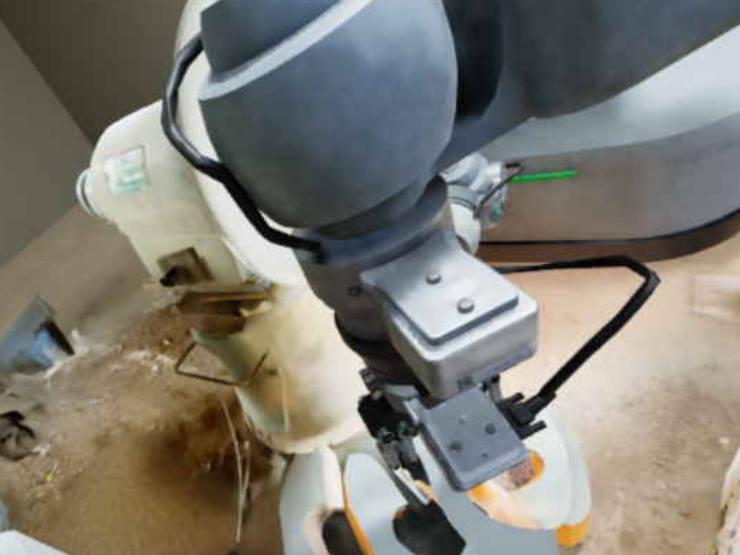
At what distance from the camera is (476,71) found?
0.198 meters

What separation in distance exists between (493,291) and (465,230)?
37.1 centimetres

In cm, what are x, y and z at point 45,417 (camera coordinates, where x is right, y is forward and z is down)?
(-88.3, 95.1, 37.7)

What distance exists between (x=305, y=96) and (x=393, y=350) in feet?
0.410

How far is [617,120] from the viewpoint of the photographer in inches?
27.95

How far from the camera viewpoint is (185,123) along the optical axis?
12.09 inches

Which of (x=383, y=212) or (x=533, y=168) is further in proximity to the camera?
(x=533, y=168)

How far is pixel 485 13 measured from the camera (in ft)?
0.596

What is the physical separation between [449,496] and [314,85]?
0.321 m

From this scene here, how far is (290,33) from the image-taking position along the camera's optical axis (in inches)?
5.44

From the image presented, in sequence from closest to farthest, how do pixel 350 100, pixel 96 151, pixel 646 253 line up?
pixel 350 100, pixel 96 151, pixel 646 253

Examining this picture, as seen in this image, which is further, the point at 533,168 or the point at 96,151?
the point at 533,168

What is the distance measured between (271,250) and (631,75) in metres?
0.275

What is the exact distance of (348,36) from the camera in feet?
0.442

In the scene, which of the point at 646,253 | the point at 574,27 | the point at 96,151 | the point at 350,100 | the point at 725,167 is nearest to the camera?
the point at 350,100

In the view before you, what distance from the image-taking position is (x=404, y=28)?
5.63 inches

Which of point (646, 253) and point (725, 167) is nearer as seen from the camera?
point (725, 167)

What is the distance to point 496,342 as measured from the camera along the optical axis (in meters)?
0.151

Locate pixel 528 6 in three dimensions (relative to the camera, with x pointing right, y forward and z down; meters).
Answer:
(0.046, 0.172, -0.084)

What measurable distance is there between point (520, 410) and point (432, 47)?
177 millimetres

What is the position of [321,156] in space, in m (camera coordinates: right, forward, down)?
(-0.019, 0.145, -0.036)

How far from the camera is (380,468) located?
1.284ft

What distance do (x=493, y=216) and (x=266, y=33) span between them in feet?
1.498
